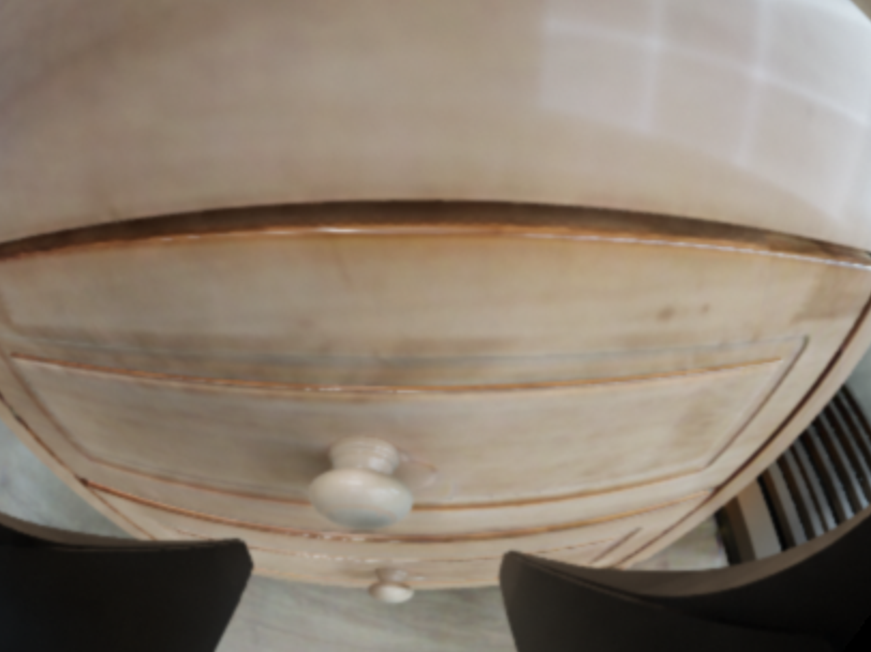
- How far would the fingers have to move in a straight line to touch pixel (24, 357), in m?
= 0.141
- What is the depth gap between the gripper fingertips and pixel (397, 372), along the approach direction only, in m?
= 0.013
- Aligning with pixel (397, 372). Lateral correction? Vertical correction, in m? Positive means right and down.
= +0.008, -0.052
- What distance separates pixel (724, 442) from the camera, in m?
= 0.121
- Lateral offset direction of pixel (724, 442) relative to the TCP: left or right?
= right
